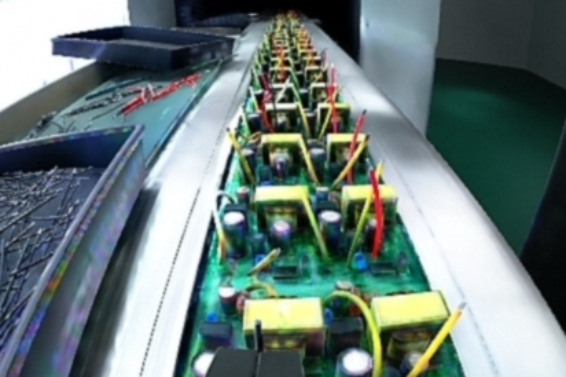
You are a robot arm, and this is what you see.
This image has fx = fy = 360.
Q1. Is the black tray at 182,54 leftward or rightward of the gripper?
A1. Pretty sure it's left.

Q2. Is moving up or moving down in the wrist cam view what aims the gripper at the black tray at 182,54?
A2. In the picture, up.

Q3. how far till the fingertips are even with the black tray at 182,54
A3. Approximately 327 mm.

